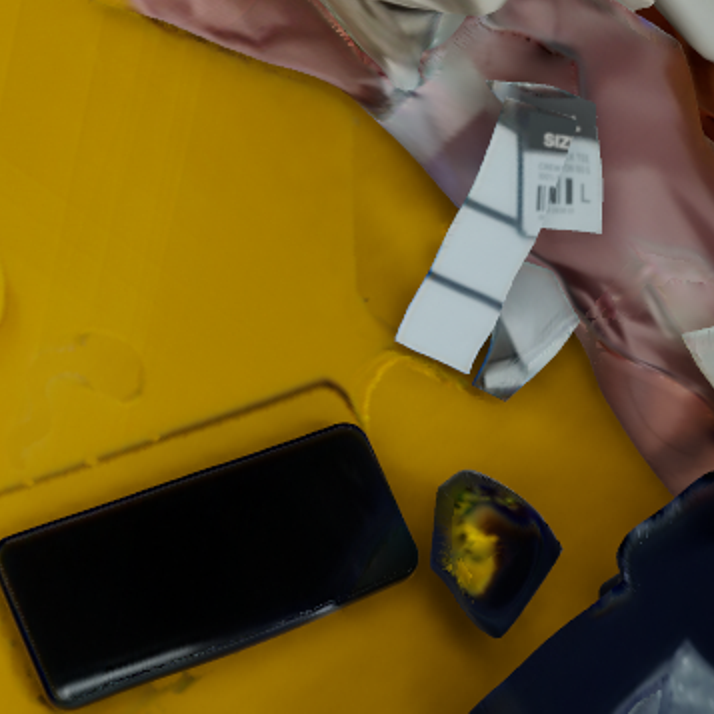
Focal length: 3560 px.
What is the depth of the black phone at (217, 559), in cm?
158.3
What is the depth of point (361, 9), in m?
1.647
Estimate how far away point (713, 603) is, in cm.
148.1
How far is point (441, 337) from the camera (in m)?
1.592
